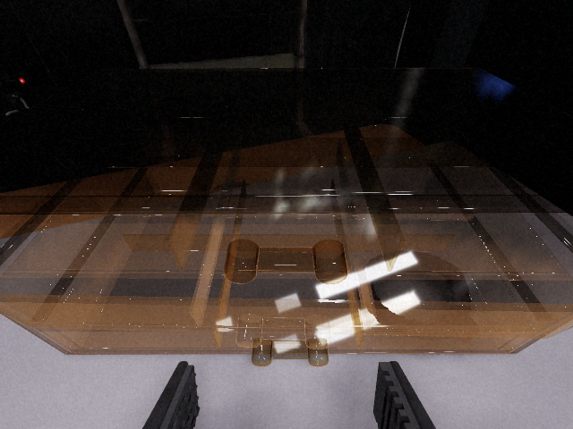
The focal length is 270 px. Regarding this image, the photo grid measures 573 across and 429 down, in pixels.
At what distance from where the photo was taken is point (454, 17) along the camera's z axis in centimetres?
92.1

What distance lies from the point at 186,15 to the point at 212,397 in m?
1.94

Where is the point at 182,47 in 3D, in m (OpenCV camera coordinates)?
(-0.628, -1.005, 1.631)

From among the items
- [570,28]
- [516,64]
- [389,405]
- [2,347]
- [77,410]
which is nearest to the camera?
[389,405]

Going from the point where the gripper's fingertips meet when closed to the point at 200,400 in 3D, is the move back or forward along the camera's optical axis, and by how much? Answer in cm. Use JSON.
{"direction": "forward", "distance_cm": 2.5}

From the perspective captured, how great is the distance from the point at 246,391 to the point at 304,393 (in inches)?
1.10

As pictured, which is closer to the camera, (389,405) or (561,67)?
(389,405)

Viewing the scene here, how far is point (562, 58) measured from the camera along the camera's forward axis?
2.682 ft

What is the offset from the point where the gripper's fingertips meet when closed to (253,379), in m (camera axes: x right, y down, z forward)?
(-0.017, 0.016, 0.032)

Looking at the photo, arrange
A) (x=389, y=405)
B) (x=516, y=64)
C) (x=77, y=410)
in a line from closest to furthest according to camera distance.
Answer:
(x=389, y=405), (x=77, y=410), (x=516, y=64)

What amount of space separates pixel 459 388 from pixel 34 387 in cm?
20.6

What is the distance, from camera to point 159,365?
5.45 inches

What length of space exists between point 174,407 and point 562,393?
0.17m

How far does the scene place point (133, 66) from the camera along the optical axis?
157.2cm

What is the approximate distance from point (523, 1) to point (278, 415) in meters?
1.35

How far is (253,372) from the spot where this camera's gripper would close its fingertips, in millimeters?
41

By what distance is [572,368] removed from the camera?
0.14m

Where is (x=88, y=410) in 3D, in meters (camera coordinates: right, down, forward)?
(-0.091, 0.091, 0.125)

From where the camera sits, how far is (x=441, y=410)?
0.409 feet

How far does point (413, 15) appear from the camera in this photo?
1.00 m

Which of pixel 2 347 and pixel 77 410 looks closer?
pixel 77 410

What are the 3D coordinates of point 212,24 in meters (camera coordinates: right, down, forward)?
(-0.437, -1.127, 1.605)

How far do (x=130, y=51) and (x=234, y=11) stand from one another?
64.1 cm

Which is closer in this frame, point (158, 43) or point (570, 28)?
point (570, 28)

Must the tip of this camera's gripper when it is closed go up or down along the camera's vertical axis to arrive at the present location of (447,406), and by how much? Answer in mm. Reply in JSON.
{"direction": "down", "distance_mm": 24}

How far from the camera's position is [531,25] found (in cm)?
88.4

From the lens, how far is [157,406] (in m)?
0.08
